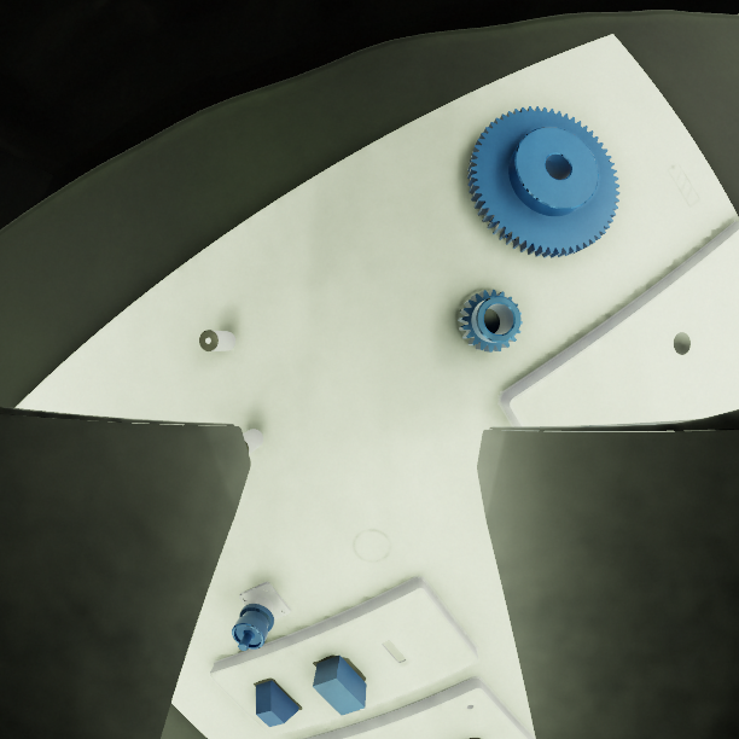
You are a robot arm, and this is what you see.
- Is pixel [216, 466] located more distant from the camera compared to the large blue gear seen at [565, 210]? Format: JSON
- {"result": false}
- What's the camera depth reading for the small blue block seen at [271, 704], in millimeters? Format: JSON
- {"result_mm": 156}
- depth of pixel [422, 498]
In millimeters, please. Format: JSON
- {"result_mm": 169}
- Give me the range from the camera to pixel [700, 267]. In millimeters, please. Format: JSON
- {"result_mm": 143}
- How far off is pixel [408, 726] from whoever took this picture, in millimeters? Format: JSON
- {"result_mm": 167}
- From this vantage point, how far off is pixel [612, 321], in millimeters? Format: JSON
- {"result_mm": 155}
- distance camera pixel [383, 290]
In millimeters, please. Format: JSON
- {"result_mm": 165}
